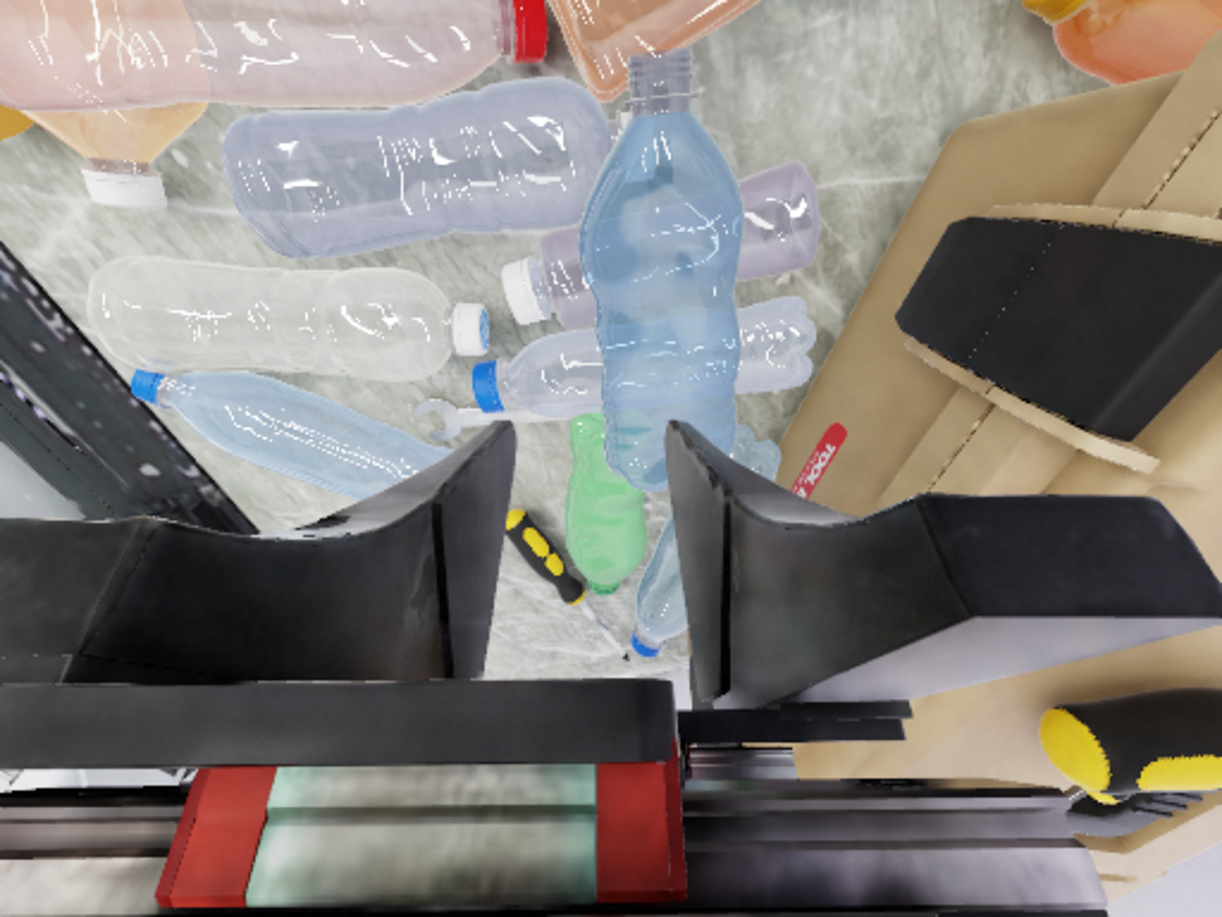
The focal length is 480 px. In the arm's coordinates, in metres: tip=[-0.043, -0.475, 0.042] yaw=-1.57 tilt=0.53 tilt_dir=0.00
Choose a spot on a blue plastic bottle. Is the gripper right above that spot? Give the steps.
Blue plastic bottle: pixel (671, 206)
Going straight down, the gripper lands at: (597, 316)
Gap right in the image ≈ 0.032 m
Gap up in the image ≈ 0.050 m
Image right, in the arm's axes = (cos(yaw), sin(yaw)) = (cos(-1.57), sin(-1.57)) = (0.001, -1.000)
Image up, in the arm's axes = (-sin(yaw), cos(yaw)) = (1.000, 0.001)
Move = gap right × image right + gap up × image up = 0.032 × (0.001, -1.000) + 0.050 × (1.000, 0.001) = (0.050, -0.032) m
Target = tip + move = (-0.043, -0.475) + (0.050, -0.032) = (0.007, -0.507) m
Length of the move = √(0.050² + (-0.032)²) = 0.059 m
Lined up (within 0.02 m)? 0.059 ≥ 0.02, so no
